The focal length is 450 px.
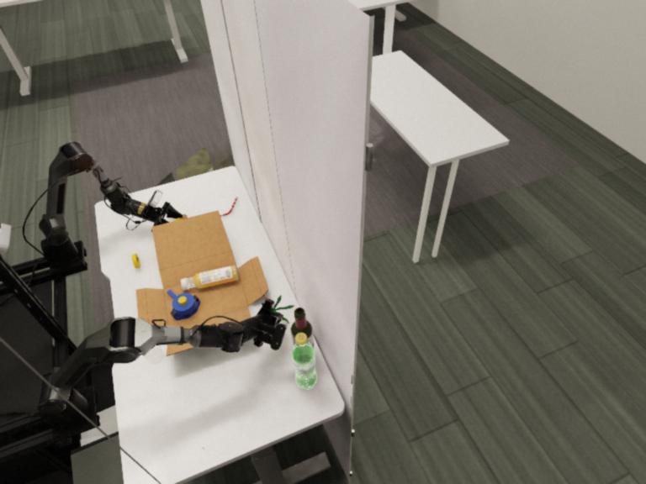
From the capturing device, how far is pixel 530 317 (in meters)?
2.31

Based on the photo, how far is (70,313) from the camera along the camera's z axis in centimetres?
241.5

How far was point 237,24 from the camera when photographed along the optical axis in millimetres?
1045

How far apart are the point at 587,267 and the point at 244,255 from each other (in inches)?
76.80

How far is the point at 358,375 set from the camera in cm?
213.0

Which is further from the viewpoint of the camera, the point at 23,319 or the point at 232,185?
the point at 232,185

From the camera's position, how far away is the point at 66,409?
3.887ft

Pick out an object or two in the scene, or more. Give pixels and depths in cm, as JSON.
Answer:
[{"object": "blue round toy", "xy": [183, 302], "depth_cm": 145.5}, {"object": "green soda bottle", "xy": [307, 360], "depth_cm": 118.0}, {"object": "orange juice bottle", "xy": [205, 277], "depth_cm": 152.6}]

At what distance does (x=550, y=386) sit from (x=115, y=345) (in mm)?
1871

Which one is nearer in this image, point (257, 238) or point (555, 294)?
point (257, 238)

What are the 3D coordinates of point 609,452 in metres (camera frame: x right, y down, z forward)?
(1.176, 0.865, 1.867)

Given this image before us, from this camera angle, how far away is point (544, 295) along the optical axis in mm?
2400

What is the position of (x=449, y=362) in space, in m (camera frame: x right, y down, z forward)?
(0.601, 0.573, 2.158)

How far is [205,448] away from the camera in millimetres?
1205

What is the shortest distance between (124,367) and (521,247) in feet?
7.14

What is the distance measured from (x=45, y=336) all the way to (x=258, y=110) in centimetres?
103.3

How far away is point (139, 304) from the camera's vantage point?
147.0 centimetres

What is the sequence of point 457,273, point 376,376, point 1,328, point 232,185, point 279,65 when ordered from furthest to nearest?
point 457,273 > point 376,376 > point 232,185 > point 1,328 > point 279,65
